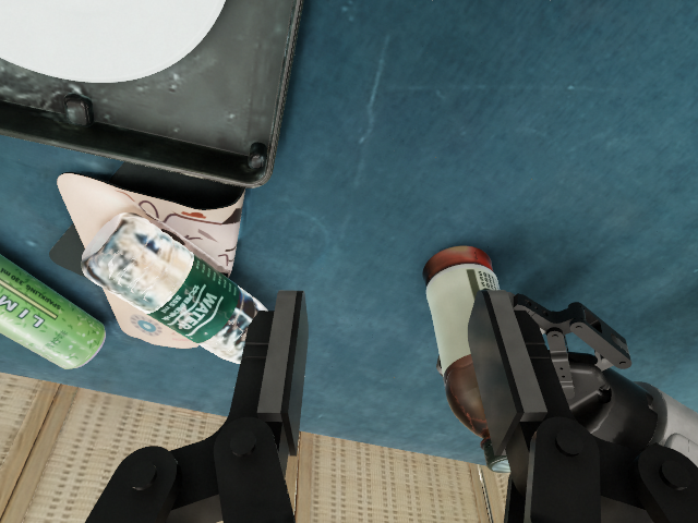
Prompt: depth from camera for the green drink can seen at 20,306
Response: 414 mm.

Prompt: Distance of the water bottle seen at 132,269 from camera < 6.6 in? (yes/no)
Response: No.

